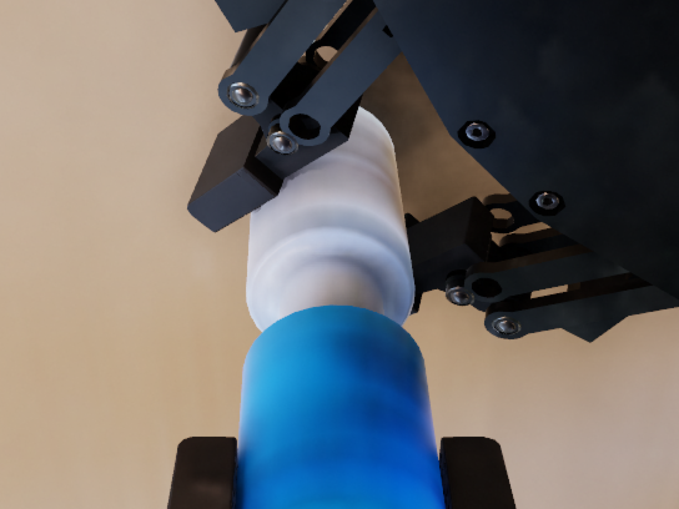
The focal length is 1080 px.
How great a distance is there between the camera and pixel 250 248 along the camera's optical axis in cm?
17.2

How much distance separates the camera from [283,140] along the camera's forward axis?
0.161 m

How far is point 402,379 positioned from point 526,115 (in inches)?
1.52

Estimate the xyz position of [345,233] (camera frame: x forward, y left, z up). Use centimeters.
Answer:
(16.0, -0.1, 0.3)

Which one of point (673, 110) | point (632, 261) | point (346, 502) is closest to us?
point (346, 502)

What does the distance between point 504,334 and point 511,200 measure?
0.023 meters

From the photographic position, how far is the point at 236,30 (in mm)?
151

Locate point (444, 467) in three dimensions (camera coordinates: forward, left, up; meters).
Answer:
(0.130, -0.013, -0.026)

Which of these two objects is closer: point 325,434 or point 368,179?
point 325,434

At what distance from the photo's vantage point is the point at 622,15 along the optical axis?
129mm

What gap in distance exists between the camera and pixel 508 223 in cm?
18.8

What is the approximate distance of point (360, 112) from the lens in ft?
0.632

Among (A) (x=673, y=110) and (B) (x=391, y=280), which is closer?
(A) (x=673, y=110)

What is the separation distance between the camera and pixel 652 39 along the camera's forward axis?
0.427 ft

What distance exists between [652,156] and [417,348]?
40 millimetres

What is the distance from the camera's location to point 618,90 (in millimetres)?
137

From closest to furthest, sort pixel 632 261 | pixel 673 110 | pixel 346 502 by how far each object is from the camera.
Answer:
pixel 346 502, pixel 673 110, pixel 632 261

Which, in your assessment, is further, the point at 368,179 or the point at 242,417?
the point at 368,179

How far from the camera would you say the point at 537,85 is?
139 mm

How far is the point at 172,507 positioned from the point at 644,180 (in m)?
0.076

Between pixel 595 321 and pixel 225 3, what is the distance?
3.11 inches

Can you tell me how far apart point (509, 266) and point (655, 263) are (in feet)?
0.077

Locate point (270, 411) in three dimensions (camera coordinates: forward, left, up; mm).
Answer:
(132, 9, -19)
